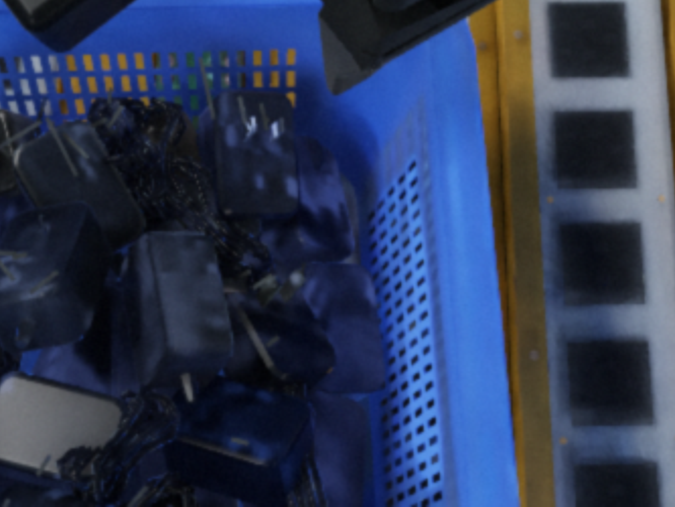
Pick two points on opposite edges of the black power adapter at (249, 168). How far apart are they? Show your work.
Real span: about 5.9 cm
Edges: (243, 89), (253, 218)
Span in pixels = sqrt((253 - 243)^2 + (218 - 89)^2) = 129 px
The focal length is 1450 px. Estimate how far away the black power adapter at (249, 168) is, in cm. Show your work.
Distance = focal length * real span / span in pixels = 1450 * 5.9 / 129 = 66.3 cm
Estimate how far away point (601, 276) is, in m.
0.699
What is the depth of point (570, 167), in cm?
71.1
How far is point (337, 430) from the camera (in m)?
0.621
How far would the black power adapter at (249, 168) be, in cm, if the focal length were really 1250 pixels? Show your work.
Distance = focal length * real span / span in pixels = 1250 * 5.9 / 129 = 57.2 cm
